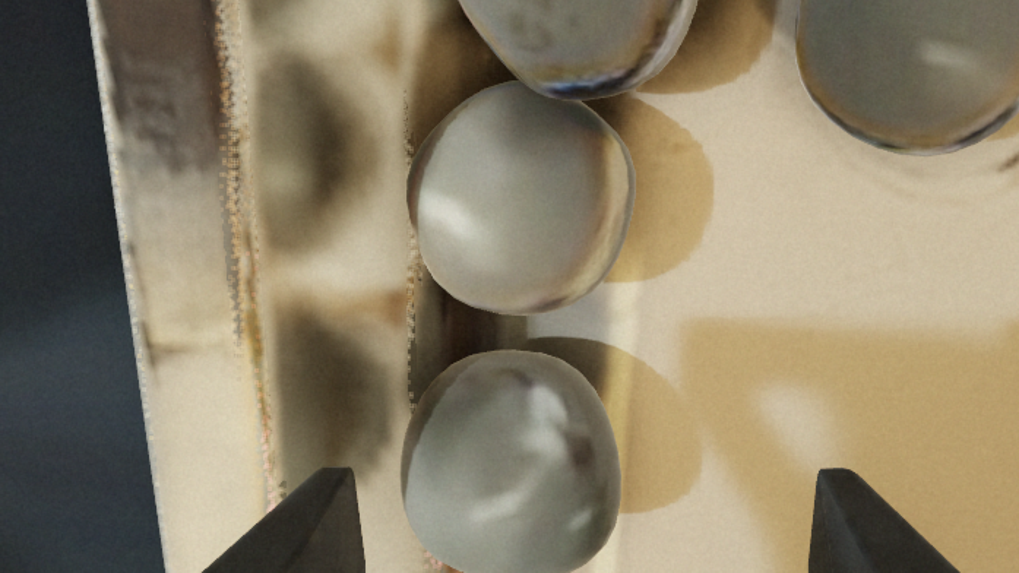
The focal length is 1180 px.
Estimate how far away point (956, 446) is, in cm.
17.7
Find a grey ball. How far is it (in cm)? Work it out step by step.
Location: (509, 486)
Edge pixels: (400, 461), (619, 461)
Size in pixels = 619 − 400 = 219 px
True size ≈ 2.9 cm
Depth = focal length × true size ÷ size in pixels = 1180 × 2.9 ÷ 219 = 15.6 cm
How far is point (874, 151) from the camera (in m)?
0.156
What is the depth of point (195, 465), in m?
0.126
